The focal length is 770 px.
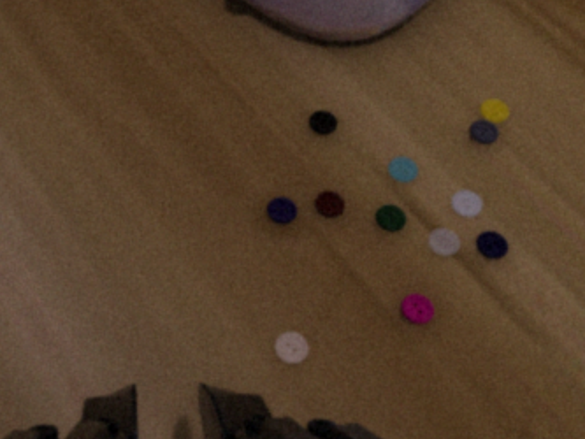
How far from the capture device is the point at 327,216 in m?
0.300

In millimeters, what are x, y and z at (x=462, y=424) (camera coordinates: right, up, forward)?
(55, -68, 268)

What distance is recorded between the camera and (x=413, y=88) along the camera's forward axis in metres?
0.344

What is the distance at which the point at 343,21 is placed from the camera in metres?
0.335

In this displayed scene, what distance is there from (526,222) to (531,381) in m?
0.065

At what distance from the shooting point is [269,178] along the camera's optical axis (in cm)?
30.7

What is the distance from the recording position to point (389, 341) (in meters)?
0.279

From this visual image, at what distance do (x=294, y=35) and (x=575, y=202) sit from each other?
133 mm

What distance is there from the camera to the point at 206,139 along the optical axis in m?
0.312

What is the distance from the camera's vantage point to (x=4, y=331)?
0.833ft

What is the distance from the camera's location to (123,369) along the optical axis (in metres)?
0.255

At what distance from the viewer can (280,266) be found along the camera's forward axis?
28.7 cm

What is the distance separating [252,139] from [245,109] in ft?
0.050

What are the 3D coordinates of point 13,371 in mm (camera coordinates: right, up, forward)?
(-94, -51, 247)

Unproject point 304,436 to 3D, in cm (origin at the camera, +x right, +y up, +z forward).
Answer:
(0.2, -4.1, 14.6)
